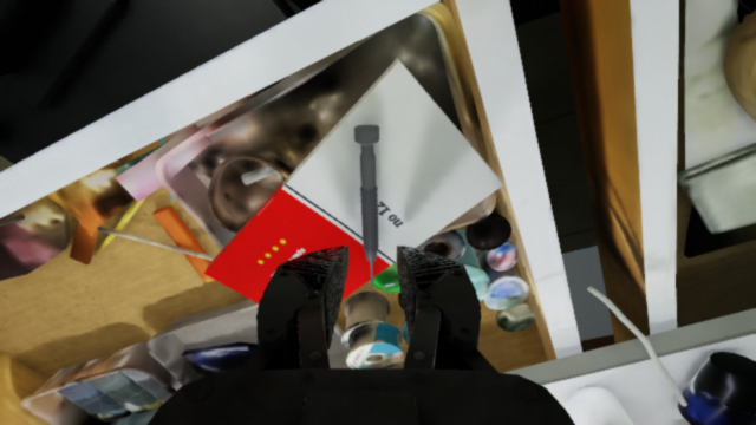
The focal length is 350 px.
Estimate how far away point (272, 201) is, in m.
0.20
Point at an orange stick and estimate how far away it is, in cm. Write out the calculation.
Location: (182, 237)
Opposite edges: (160, 207), (192, 250)
Apparent size = √((192 - 160)² + (250 - 207)²) = 54 px
Physical size ≈ 4.0 cm
Depth = focal length · physical size / apparent size = 350 · 4.0 / 54 = 25.9 cm
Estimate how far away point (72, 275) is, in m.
0.30
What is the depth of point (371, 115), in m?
0.17
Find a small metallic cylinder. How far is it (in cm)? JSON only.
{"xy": [363, 312], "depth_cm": 30.2}
